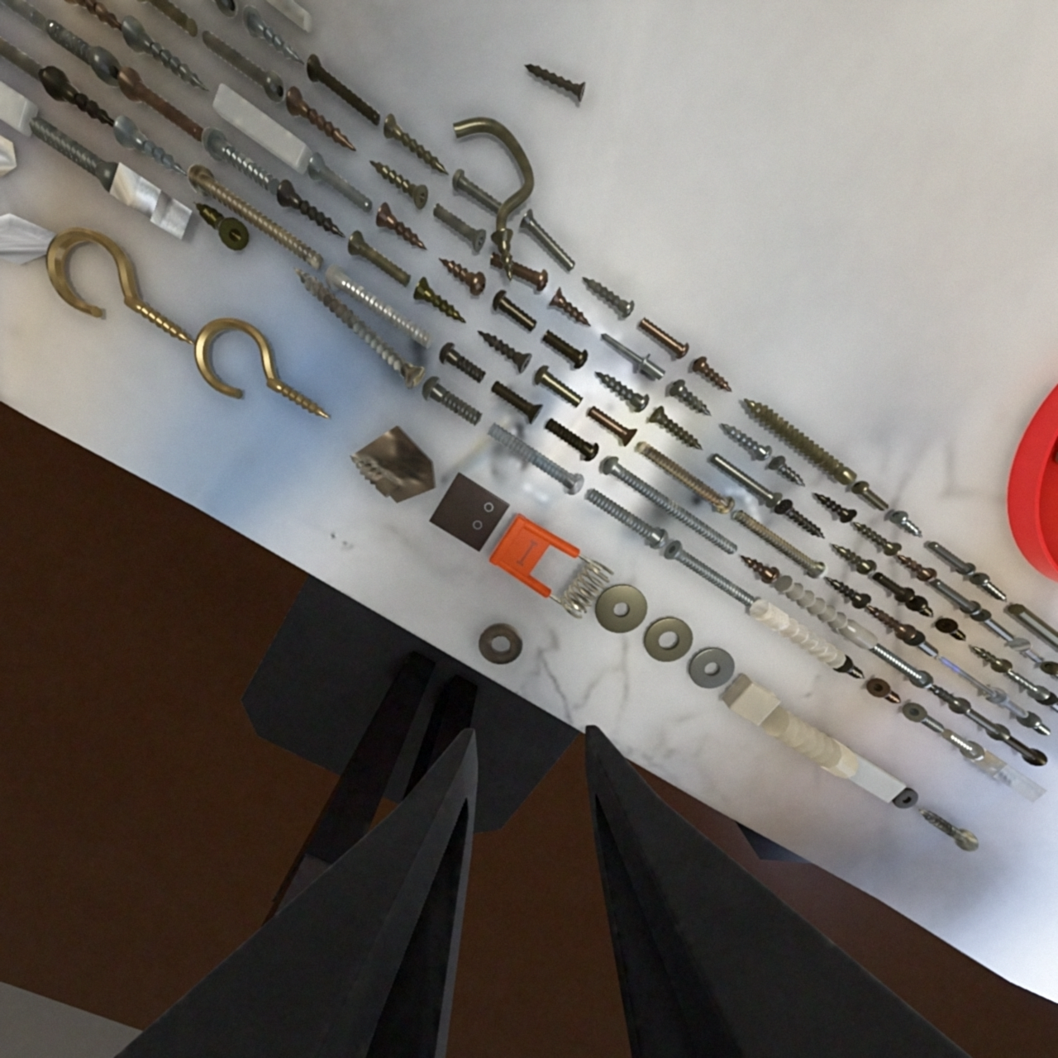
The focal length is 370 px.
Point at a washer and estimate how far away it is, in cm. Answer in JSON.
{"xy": [505, 630], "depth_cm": 14.9}
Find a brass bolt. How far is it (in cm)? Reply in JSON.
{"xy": [722, 502], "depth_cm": 13.3}
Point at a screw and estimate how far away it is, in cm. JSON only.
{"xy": [346, 284], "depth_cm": 11.5}
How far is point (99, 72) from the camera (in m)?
0.10
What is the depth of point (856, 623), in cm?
14.5
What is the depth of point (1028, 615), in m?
0.15
